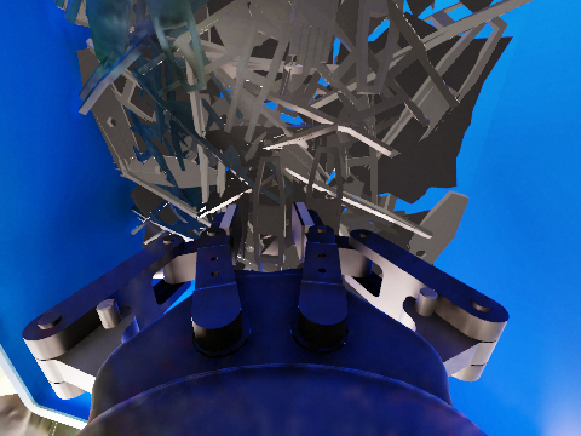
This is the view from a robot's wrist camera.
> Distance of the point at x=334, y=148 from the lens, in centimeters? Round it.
15 cm, roughly.
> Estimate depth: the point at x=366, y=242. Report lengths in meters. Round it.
It's about 0.11 m away.
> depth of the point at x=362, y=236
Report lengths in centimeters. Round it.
It's about 11 cm away.
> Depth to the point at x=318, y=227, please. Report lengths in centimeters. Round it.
12 cm, roughly.
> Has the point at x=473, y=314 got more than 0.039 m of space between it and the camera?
yes
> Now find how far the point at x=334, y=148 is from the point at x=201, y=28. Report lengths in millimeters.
About 99 mm, straight-line.
